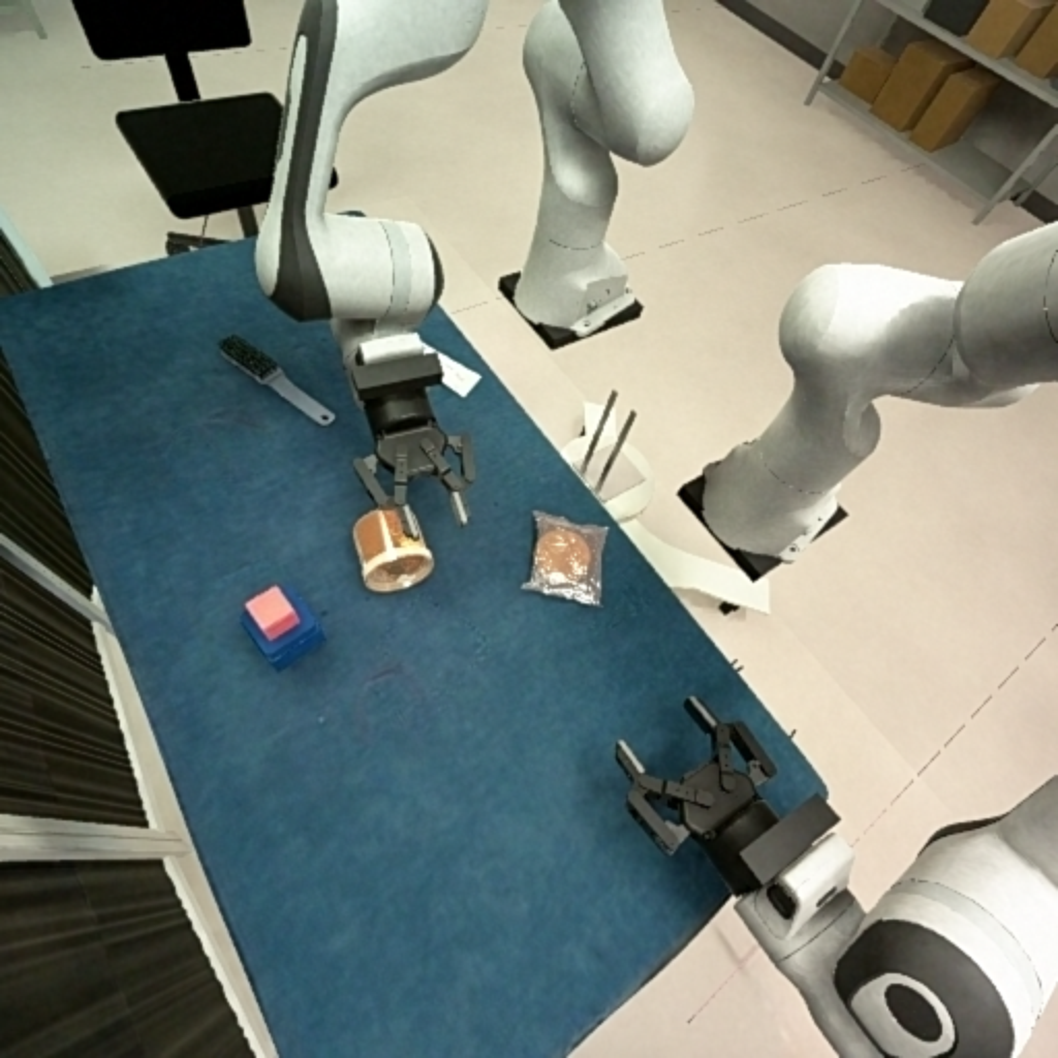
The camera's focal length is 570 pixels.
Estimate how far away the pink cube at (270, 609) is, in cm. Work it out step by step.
Real span ≈ 4.5 cm
Edge pixels: (261, 595), (285, 631)
Span in pixels = sqrt((285 - 261)^2 + (631 - 595)^2) = 43 px
Distance = focal length * real span / span in pixels = 570 * 4.5 / 43 = 59.7 cm
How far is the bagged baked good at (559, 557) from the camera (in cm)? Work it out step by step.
Real span ≈ 9.2 cm
Edge pixels: (533, 553), (600, 564)
Span in pixels = sqrt((600 - 533)^2 + (564 - 553)^2) = 68 px
Distance = focal length * real span / span in pixels = 570 * 9.2 / 68 = 77.1 cm
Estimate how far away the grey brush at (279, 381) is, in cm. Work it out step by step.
Real span ≈ 21.2 cm
Edge pixels: (221, 340), (334, 421)
Span in pixels = sqrt((334 - 221)^2 + (421 - 340)^2) = 139 px
Distance = focal length * real span / span in pixels = 570 * 21.2 / 139 = 86.9 cm
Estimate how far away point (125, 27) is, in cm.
142.6
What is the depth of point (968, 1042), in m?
0.344
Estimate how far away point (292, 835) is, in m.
0.573
